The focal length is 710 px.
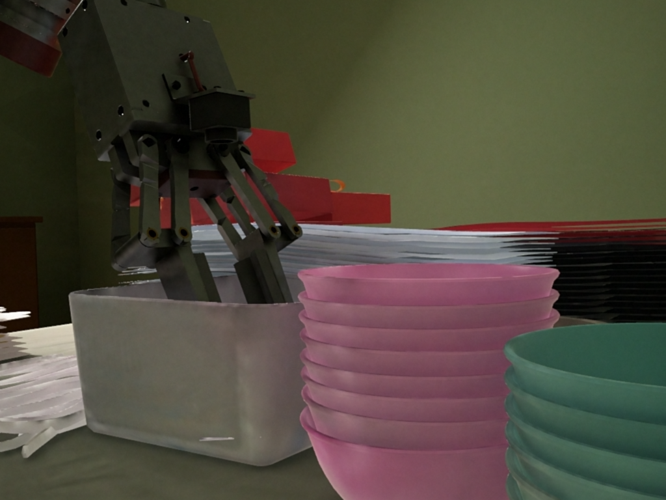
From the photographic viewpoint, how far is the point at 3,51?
655 mm

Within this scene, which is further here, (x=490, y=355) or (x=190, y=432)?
(x=190, y=432)

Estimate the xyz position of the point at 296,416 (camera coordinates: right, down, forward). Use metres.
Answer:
(-0.014, 0.065, 0.277)

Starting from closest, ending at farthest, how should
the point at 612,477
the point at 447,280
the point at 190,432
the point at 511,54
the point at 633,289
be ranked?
the point at 612,477 → the point at 447,280 → the point at 190,432 → the point at 633,289 → the point at 511,54

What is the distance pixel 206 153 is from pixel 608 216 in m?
1.837

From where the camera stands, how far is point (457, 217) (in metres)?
2.276

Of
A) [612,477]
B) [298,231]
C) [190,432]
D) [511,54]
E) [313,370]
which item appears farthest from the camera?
[511,54]

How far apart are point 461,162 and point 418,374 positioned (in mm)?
2129

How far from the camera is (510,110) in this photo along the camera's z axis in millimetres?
2162

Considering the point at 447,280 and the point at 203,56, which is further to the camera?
the point at 203,56

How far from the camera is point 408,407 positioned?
0.621 feet

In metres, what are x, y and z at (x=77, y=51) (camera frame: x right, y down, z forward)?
(-0.138, -0.107, 0.380)

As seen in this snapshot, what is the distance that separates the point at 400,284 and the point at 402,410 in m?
0.034

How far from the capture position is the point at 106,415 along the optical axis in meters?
0.315

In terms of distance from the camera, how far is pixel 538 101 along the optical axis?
2111 millimetres

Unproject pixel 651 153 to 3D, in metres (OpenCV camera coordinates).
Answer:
(0.877, -0.266, 1.942)

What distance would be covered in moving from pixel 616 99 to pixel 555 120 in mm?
176

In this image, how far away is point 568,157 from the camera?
206.9 centimetres

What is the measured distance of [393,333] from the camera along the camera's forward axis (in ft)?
0.618

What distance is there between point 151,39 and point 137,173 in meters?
0.077

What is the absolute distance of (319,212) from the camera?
77.1 centimetres

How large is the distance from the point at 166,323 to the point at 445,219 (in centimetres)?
206.7

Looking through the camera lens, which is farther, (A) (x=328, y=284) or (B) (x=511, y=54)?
(B) (x=511, y=54)
